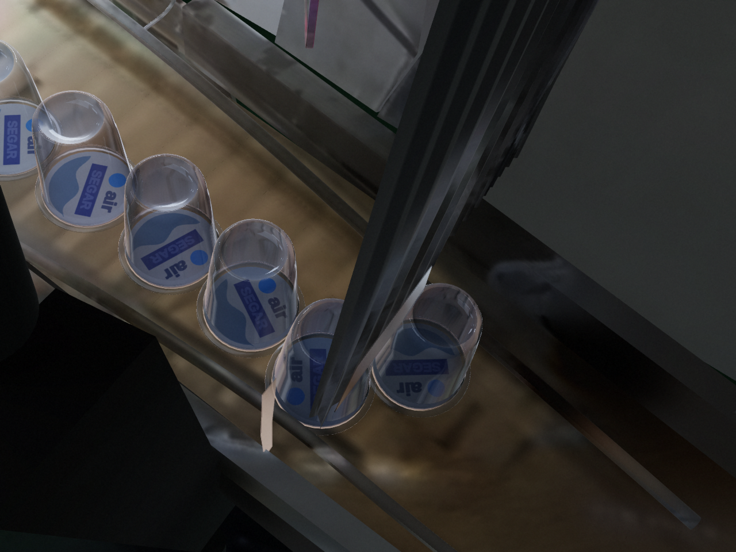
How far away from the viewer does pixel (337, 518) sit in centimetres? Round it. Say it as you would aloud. fifty-one centimetres
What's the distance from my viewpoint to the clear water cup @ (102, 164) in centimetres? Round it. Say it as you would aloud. fifty-five centimetres
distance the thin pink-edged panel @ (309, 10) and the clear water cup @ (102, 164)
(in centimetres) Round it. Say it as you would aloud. nineteen centimetres
